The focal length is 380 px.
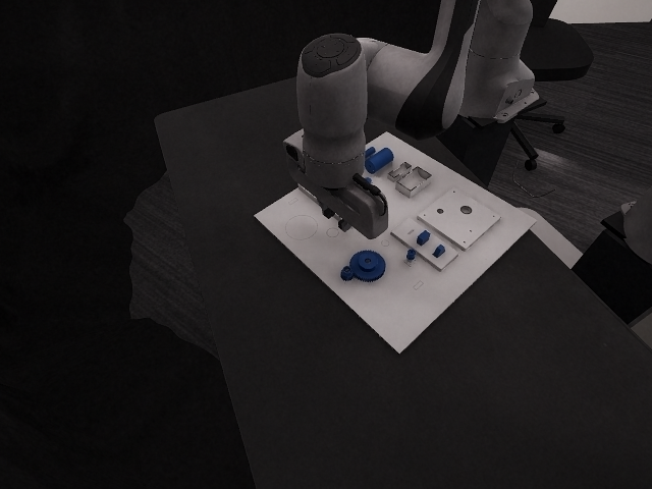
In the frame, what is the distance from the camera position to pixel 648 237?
2.120ft

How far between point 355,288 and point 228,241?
0.261 metres

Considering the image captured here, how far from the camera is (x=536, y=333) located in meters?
0.590

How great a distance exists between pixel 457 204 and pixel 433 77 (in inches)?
13.51

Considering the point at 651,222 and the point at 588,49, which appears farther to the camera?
the point at 588,49

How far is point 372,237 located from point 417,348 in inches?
7.26

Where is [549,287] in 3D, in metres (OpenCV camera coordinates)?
(0.373, 0.072, 0.637)

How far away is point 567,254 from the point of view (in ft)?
4.260

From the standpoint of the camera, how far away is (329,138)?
47.3 centimetres

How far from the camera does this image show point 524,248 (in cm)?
68.8

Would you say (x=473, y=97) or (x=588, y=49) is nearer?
(x=473, y=97)

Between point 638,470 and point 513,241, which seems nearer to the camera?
point 638,470

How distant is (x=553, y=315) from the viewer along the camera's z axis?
0.607m

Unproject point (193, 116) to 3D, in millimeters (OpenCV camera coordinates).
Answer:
(-345, -331, 984)

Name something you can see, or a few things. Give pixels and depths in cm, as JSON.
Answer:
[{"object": "large blue gear", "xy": [361, 265], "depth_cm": 64.8}, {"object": "large blue cylinder", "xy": [377, 159], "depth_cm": 79.4}]

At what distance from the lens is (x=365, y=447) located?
504 millimetres

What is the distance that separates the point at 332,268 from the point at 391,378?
0.687 ft

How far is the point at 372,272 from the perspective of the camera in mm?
651
